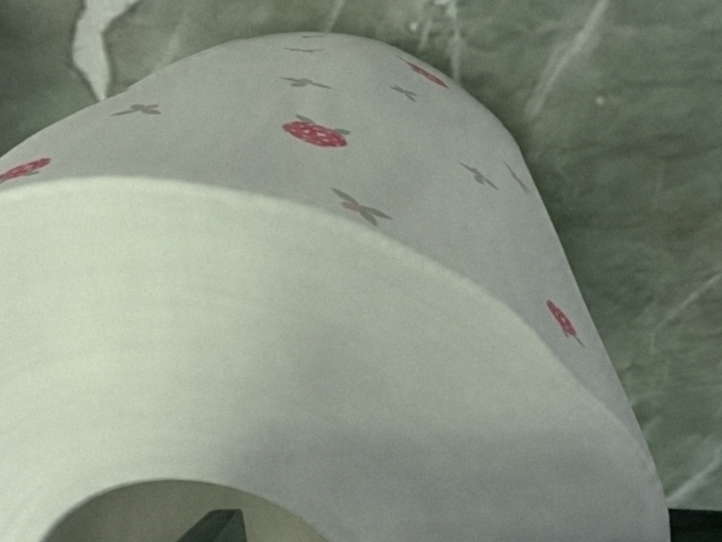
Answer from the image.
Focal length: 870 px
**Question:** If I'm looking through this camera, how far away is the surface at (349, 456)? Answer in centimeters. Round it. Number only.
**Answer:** 9

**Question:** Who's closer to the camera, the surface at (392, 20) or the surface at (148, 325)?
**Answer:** surface at (148, 325)

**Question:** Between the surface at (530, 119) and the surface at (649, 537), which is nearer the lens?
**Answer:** surface at (649, 537)

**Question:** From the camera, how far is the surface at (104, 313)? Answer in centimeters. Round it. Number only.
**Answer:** 9

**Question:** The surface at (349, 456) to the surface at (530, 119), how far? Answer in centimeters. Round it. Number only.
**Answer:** 12

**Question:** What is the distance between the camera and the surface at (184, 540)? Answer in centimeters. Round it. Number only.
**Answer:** 10

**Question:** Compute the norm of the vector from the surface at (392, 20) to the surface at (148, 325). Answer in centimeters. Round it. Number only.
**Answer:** 12

